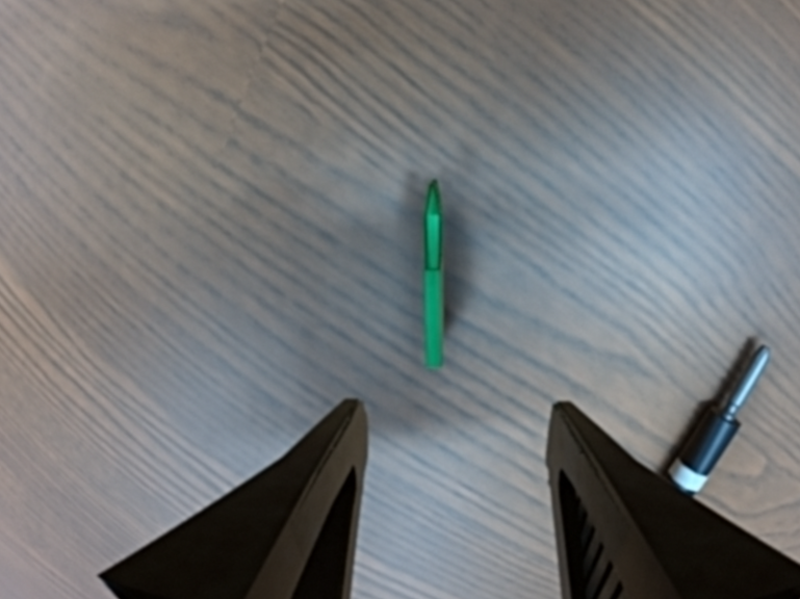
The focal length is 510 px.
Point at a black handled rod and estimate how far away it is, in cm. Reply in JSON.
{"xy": [688, 470], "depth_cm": 15.0}
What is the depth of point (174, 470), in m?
0.160
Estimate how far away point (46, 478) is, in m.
0.163
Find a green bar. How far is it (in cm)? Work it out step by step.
Position in the image: (437, 302)
Edge pixels: (432, 179), (434, 368)
Span in the image = sqrt((434 - 432)**2 + (368 - 179)**2) = 189 px
Physical span ~ 4.8 cm
Distance from the camera = focal length * physical span / span in the image = 510 * 4.8 / 189 = 13.0 cm
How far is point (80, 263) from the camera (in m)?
0.145
